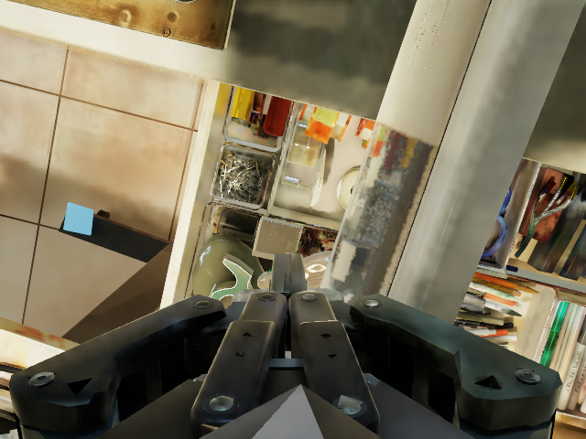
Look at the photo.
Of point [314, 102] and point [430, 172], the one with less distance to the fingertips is point [430, 172].
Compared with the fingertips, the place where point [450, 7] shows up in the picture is higher.
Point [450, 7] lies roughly 161 mm from the fingertips.
